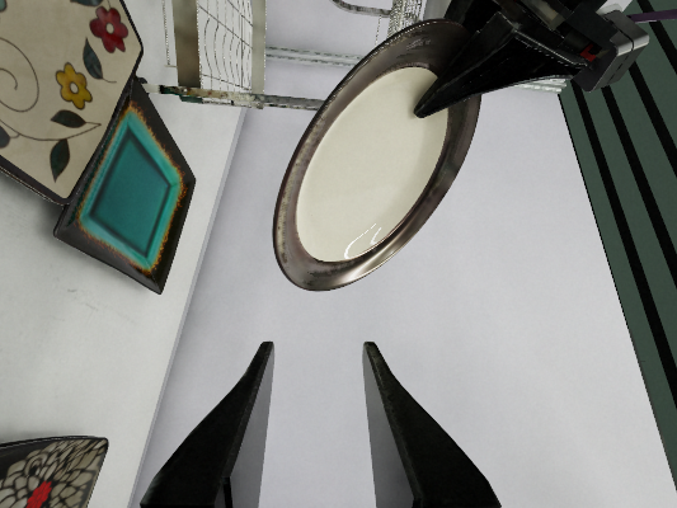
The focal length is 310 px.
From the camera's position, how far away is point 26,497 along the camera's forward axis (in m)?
0.255

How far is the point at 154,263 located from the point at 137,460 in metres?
0.332

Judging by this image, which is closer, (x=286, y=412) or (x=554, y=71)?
(x=554, y=71)

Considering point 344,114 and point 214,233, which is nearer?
point 344,114

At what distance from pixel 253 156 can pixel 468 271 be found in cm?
59.7

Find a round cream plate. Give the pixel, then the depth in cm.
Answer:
(327,226), 27.4 cm

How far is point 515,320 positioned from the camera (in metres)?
0.675

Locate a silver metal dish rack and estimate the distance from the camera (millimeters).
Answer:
(182,24), 352 millimeters

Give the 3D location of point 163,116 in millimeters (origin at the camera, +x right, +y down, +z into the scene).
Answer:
(-261, -204, 435)

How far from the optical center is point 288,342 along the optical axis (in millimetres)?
606

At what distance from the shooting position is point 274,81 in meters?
0.907

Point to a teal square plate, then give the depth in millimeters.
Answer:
[106, 213], 326 millimeters

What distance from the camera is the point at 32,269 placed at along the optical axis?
10.11 inches

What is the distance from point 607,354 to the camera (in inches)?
26.20

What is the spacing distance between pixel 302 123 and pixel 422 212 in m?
0.626

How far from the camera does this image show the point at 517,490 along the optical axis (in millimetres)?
548

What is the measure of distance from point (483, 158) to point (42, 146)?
905 mm

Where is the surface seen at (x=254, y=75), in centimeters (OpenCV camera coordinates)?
(-19.3, -40.8, 68.5)

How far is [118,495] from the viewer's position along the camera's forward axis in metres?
0.434

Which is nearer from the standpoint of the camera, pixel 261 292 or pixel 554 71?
pixel 554 71
